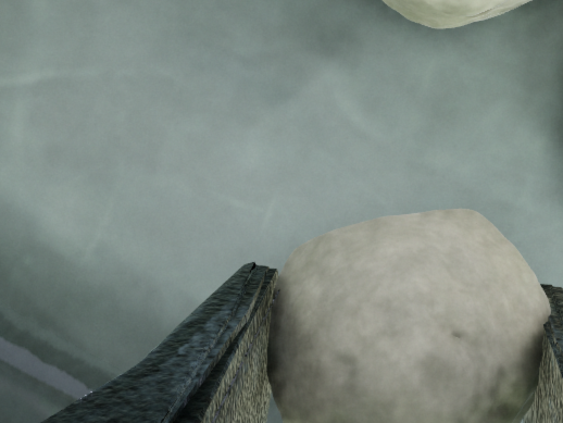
| the point at (x=415, y=421) z-depth | 12.5 centimeters |
| direct distance the point at (x=415, y=421)–the point at (x=190, y=2) | 8.0 centimeters |
| depth to the point at (x=459, y=294) | 12.7 centimeters |
| dist the point at (x=532, y=361) to the point at (x=366, y=234) | 2.2 centimeters |
| spatial distance the point at (x=510, y=394) to the point at (x=32, y=218) | 9.4 centimeters |
